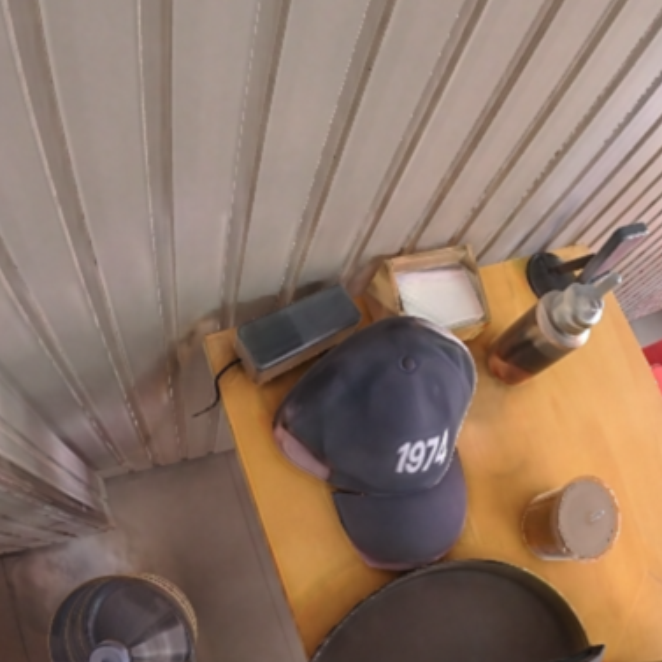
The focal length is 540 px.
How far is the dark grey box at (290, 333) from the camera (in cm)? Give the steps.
Actual span ≈ 13.5 cm
Opposite edges: (240, 359), (354, 302)
Span in the image = √((354 − 240)² + (359 − 302)²) = 127 px
Depth = focal length × actual span ÷ span in the image = 540 × 13.5 ÷ 127 = 57.4 cm
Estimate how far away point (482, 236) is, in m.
0.60
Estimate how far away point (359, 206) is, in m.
0.47
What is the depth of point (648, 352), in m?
1.20
